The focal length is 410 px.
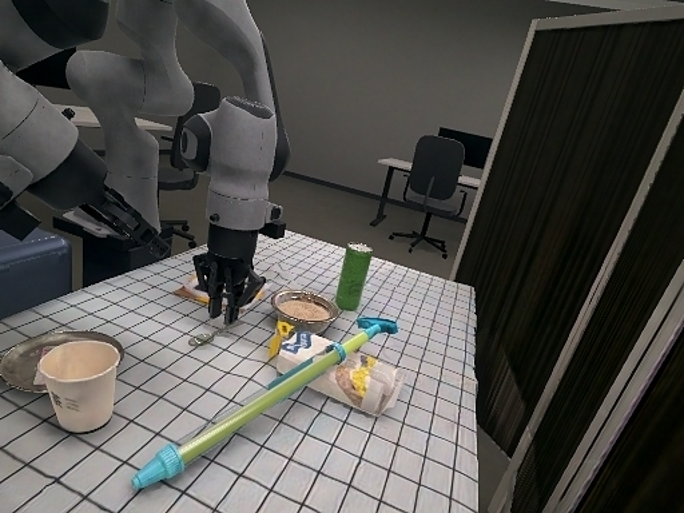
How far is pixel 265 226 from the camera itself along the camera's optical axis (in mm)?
677

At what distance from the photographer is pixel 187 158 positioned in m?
0.617

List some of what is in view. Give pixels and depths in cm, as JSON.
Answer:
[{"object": "paper cup", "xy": [80, 408], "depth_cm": 43.6}, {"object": "green drink can", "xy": [354, 262], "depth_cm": 84.2}]

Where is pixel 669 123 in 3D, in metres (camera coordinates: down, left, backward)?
(-0.304, -0.750, -0.937)

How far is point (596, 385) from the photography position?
2.594ft

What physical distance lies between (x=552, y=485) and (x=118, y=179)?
1117 mm

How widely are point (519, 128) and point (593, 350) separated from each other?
72.5 cm

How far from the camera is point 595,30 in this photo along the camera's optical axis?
1.098 metres

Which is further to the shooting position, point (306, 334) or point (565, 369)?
point (565, 369)

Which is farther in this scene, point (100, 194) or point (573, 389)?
point (573, 389)

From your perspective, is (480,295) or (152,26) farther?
(480,295)

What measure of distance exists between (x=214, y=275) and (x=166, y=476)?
12.06 inches

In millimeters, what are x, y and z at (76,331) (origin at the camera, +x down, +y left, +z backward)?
(111, 391, -603)

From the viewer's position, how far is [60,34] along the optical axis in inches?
14.68

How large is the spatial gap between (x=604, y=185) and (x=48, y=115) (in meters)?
1.178

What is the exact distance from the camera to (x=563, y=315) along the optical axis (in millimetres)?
1157

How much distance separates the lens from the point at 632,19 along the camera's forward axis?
101.3 cm

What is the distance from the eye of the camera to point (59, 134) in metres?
0.393
